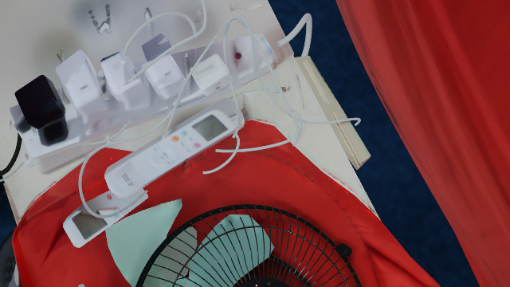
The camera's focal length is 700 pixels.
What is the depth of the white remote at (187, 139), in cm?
79.8
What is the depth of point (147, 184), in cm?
80.4
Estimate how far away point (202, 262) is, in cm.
73.5
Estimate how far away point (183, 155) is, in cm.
80.0
